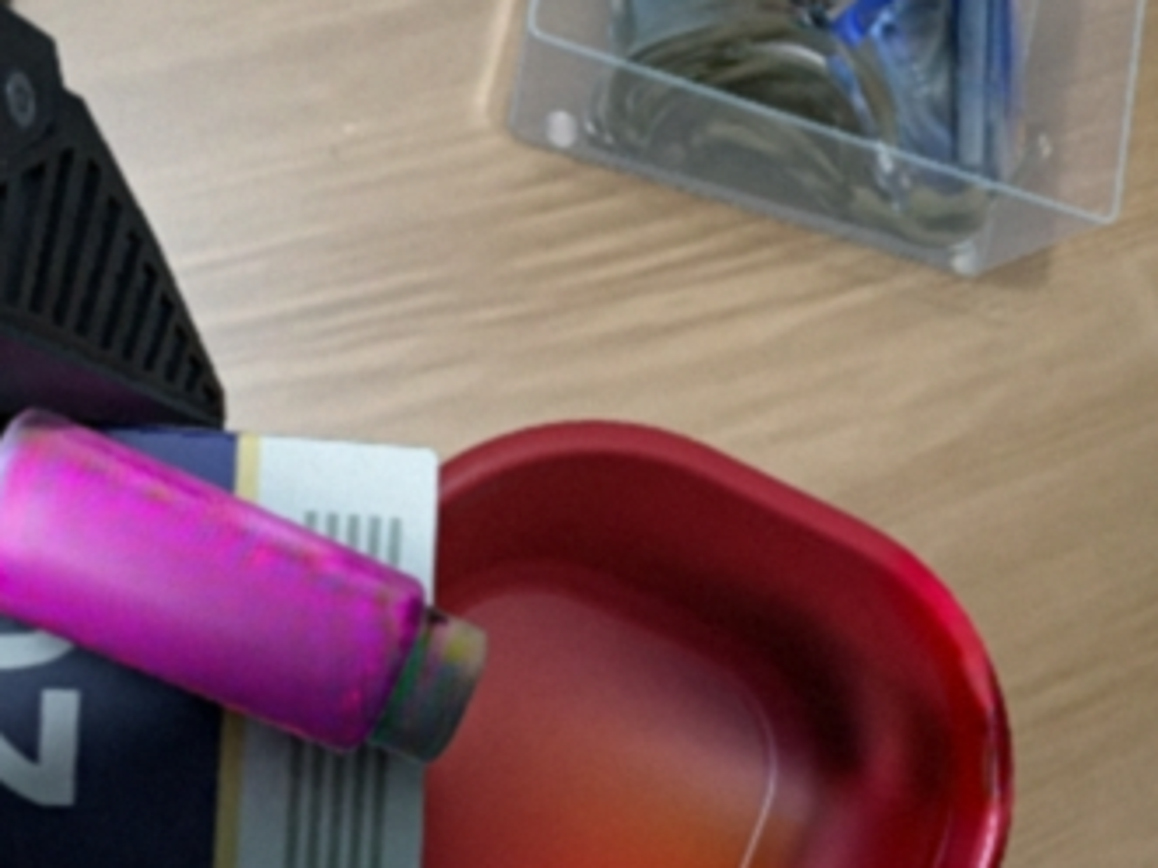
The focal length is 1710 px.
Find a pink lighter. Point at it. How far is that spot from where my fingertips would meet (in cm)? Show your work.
Where the fingertips would meet: at (122, 677), depth ~ 20.3 cm
Pink lighter: at (330, 673), depth ~ 18.5 cm
Forward = object depth - fingertip depth = 18.5 - 20.3 = -1.8 cm
Right of the fingertips ~ 2.9 cm
Down from the fingertips ~ -0.1 cm
Straight-line distance = sqrt(forward**2 + right**2 + down**2) = sqrt((-1.8)**2 + 2.9**2 + (-0.1)**2) = 3.4 cm
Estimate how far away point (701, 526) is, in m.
0.29
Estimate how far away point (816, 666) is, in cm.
32.4
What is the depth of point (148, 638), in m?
0.18
